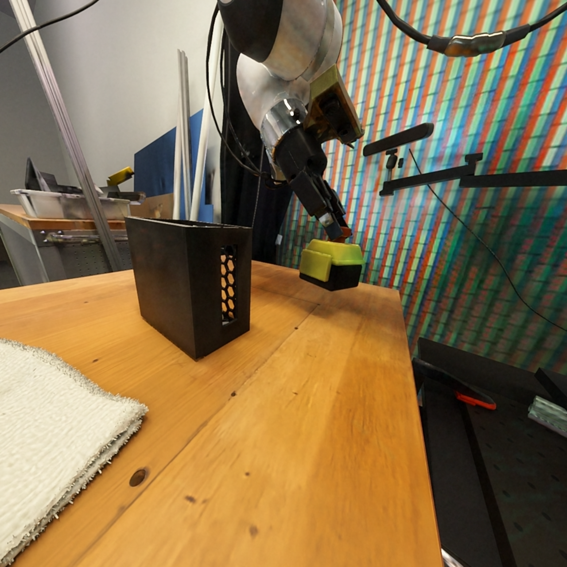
Operator: Work out how far the emergency stop button at [328, 269] is from the white towel at [44, 397]. I need it in millimeters.
Robot: 289 millimeters
Operator: Work out how far the black container at [158, 259] is from point [247, 560]. I need it in millimeters.
Robot: 215 millimeters
Operator: Work out how far point [455, 469] is from point [376, 471]. I need it in millimeters.
Robot: 183 millimeters
Operator: Work out how far point [102, 429] is from point [243, 113]. I need it in millimeters.
Robot: 977 millimeters
Operator: Work out how far point [353, 110] is from point [175, 478]. I need it in millimeters.
Robot: 453 millimeters
Operator: Give me the depth of the emergency stop button at [328, 269]. I need it in millimeters.
Robot: 273 millimeters
